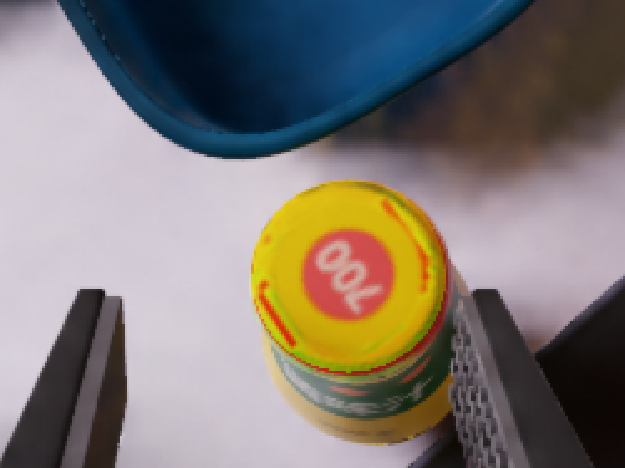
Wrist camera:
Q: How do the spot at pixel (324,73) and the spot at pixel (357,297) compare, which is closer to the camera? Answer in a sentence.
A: That would be the spot at pixel (357,297).
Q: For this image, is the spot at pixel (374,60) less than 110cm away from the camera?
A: yes
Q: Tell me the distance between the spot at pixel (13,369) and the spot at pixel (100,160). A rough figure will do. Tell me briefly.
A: approx 9cm
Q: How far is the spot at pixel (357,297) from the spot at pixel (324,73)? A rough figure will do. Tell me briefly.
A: Roughly 27cm in a straight line.
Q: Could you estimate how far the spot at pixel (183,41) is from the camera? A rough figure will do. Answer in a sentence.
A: It's about 49cm away.
